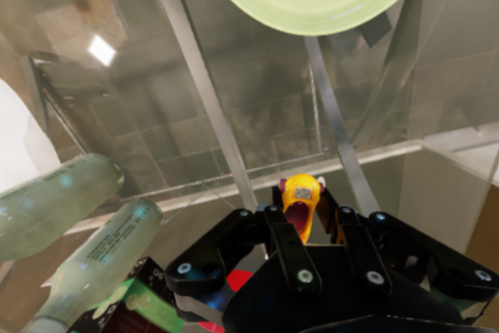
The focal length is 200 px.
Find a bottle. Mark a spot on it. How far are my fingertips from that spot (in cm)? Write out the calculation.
Where the fingertips would meet: pixel (298, 196), depth: about 17.1 cm
Bottle: pixel (9, 218), depth: about 13.0 cm
Ahead = object depth - fingertip depth = 13.0 - 17.1 = -4.1 cm
Right of the fingertips: about -19.5 cm
Down from the fingertips: about 1.4 cm
Total distance = sqrt(ahead^2 + right^2 + down^2) = sqrt((-4.1)^2 + (-19.5)^2 + 1.4^2) = 20.0 cm
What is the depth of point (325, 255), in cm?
9.2
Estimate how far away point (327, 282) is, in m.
0.077
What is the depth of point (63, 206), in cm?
15.9
